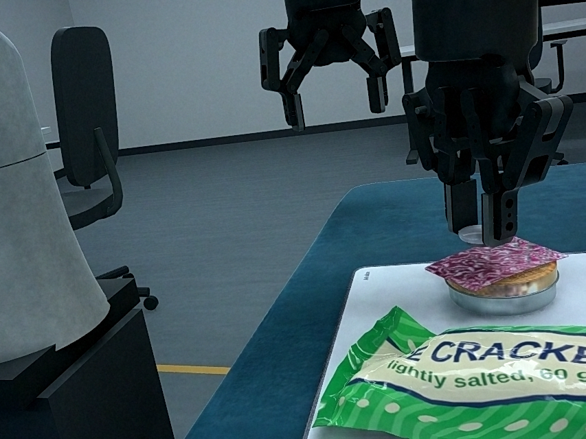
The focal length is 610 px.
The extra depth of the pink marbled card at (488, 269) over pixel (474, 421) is 13.2 cm.
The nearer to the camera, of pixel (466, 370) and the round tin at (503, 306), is pixel (466, 370).
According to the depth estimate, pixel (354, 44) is 61.3 cm from the camera.
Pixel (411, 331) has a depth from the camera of 36.7 cm.
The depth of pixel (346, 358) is 36.3 cm.
